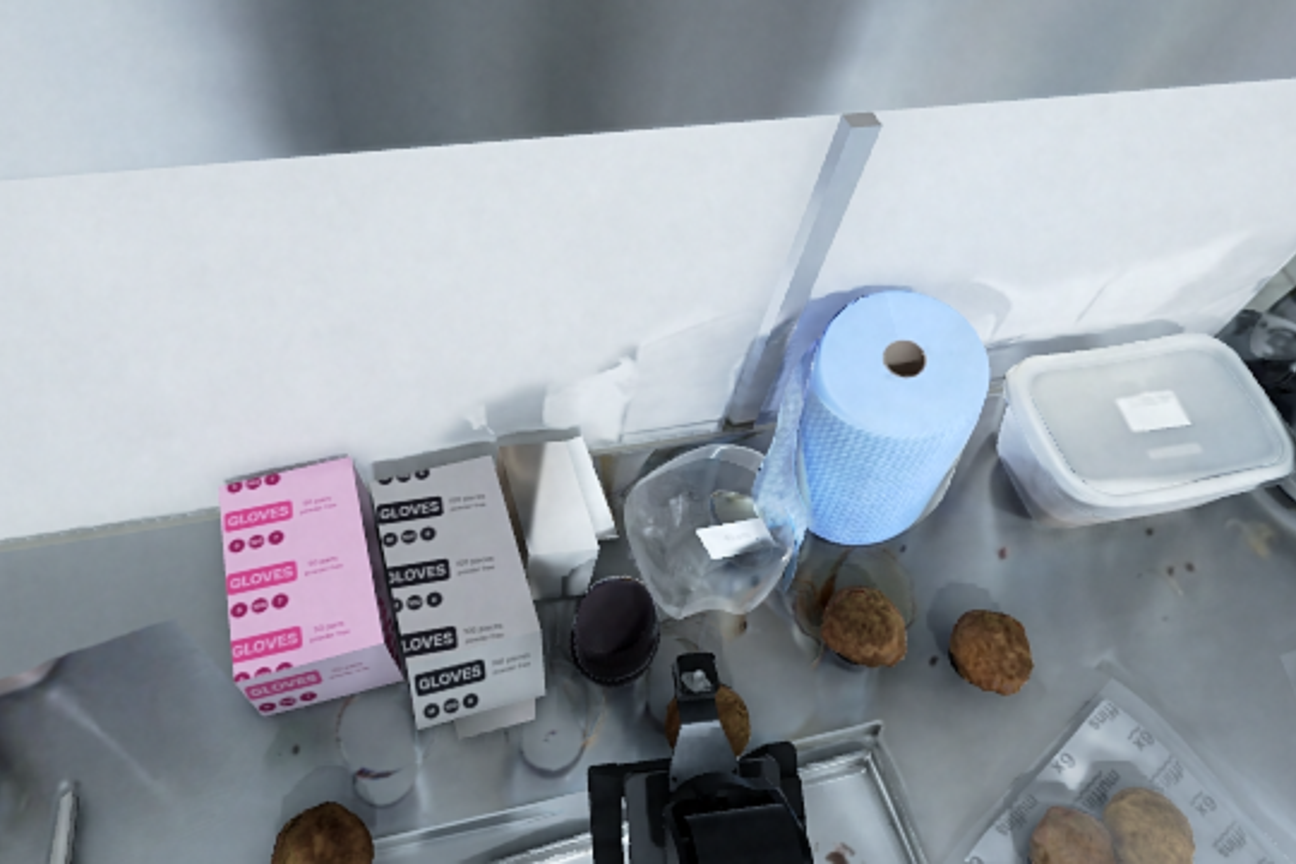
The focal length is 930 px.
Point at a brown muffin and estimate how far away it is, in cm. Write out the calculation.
Pixel: (846, 615)
Opposite edges: (820, 625), (904, 625)
Size in the image = 904 − 820 = 84 px
Real size ≈ 7.5 cm
Distance = focal length × real size / size in the image = 930 × 7.5 / 84 = 83.0 cm
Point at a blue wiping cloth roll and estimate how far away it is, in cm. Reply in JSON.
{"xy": [918, 402], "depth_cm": 78.5}
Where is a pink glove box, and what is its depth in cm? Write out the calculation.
Pixel: (327, 608)
Opposite edges: (280, 472), (323, 700)
Size in the image = √((323 − 280)² + (700 − 472)²) = 232 px
Real size ≈ 21.0 cm
Distance = focal length × real size / size in the image = 930 × 21.0 / 232 = 84.2 cm
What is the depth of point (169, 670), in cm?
80.1
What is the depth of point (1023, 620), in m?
0.910
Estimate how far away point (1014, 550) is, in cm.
95.1
